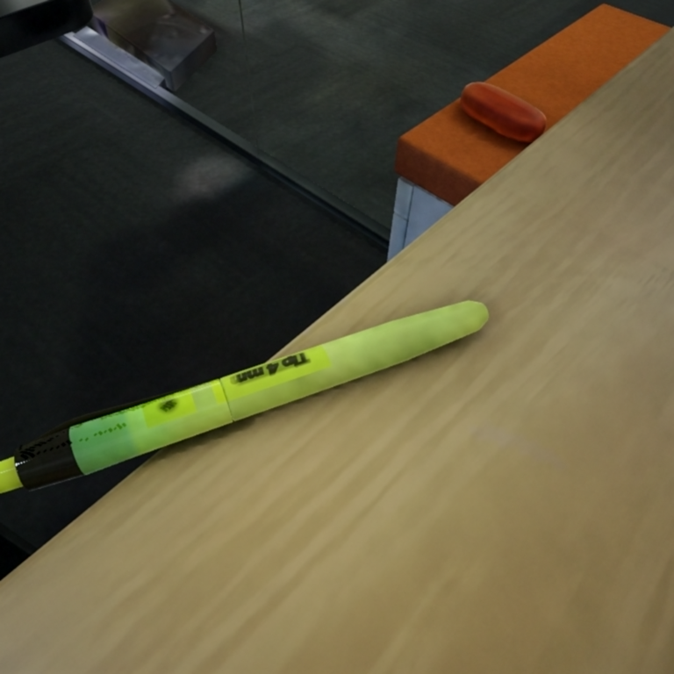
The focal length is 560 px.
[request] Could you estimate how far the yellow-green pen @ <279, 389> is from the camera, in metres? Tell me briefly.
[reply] The depth is 0.154m.
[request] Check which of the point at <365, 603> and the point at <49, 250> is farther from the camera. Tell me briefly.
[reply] The point at <49, 250> lies farther out.
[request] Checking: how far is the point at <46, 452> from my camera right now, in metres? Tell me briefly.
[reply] 0.139m, roughly.
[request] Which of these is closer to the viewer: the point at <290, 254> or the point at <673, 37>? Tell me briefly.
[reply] the point at <673, 37>
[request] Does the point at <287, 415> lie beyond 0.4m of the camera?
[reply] nope
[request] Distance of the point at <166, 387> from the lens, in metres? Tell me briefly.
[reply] Looks like 0.987m.
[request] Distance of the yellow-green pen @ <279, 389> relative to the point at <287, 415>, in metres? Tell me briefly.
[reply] They're about 0.011m apart.
